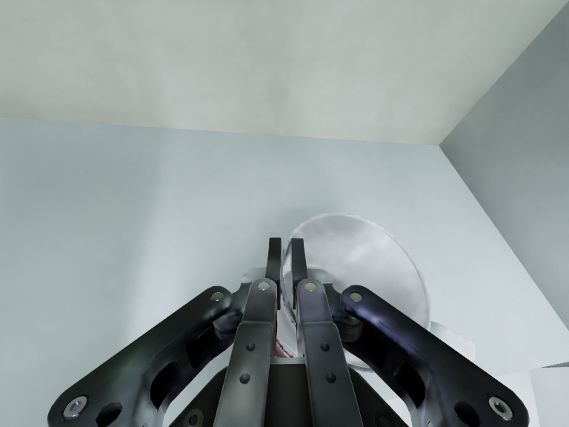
(1) What is the depth value of the spot at pixel (404,127), in inches?
Solution: About 14.4 in.
(2) Find the distance between the spot at pixel (527,169) and the camera. (Unit: inches)
Solution: About 11.3 in.
(3) Estimate how far from the lens the spot at pixel (83,63) is. (Unit: inches)
Solution: About 9.5 in.
(4) the depth at the spot at pixel (83,93), in inches?
Solution: About 10.4 in.
